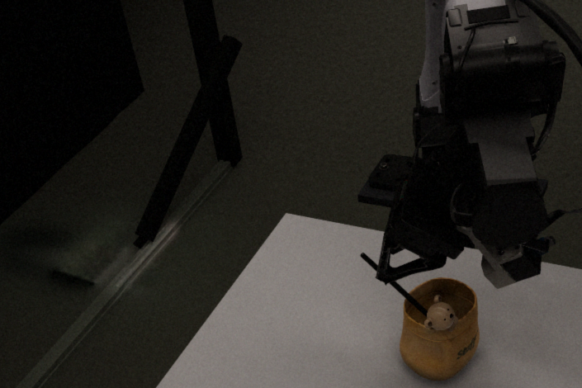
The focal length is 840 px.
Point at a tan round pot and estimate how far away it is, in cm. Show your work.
Location: (448, 328)
Edges: (435, 380), (446, 278)
Size in pixels = sqrt((446 - 435)^2 + (380 - 278)^2) = 103 px
Real size ≈ 10.9 cm
Depth = focal length * real size / size in pixels = 840 * 10.9 / 103 = 88.9 cm
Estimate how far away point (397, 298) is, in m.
0.998
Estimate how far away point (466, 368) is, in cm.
89.8
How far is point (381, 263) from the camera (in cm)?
82.7
